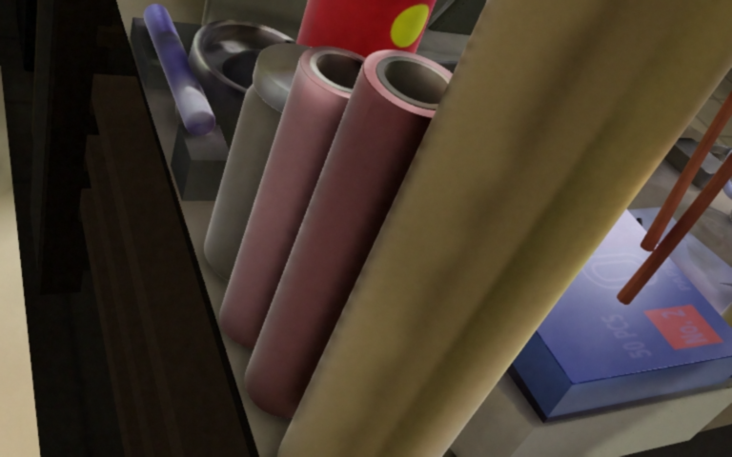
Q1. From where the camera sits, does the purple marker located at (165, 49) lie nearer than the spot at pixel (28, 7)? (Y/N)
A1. Y

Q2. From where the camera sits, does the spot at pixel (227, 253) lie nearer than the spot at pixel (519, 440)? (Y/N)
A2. N

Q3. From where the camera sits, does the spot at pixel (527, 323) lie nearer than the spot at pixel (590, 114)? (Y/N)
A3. N

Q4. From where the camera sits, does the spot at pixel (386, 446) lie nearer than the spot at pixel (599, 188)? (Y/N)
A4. N

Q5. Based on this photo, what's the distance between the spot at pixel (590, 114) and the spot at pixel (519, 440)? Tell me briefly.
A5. approx 8.4 inches

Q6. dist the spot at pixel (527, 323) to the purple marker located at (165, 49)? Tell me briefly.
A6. 14.8 inches or so.

